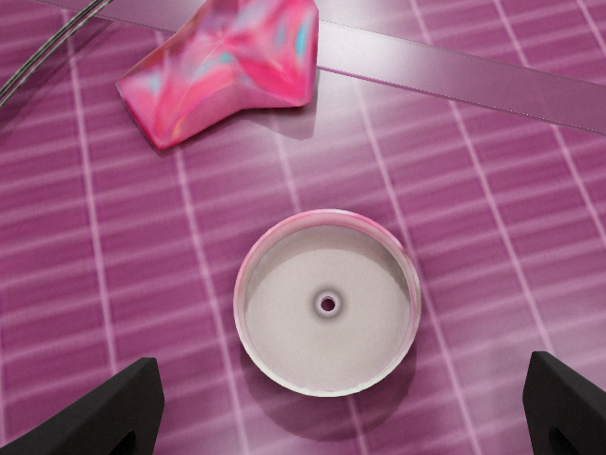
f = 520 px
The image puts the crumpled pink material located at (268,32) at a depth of 17 cm.
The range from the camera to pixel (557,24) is 19 cm.
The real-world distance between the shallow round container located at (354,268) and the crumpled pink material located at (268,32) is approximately 8 cm.
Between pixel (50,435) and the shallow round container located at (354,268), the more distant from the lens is the shallow round container located at (354,268).
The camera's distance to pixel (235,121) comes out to 18 cm.
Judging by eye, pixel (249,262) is 15 cm from the camera.
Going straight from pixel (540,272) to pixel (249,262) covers 9 cm.
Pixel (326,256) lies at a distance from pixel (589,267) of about 8 cm.
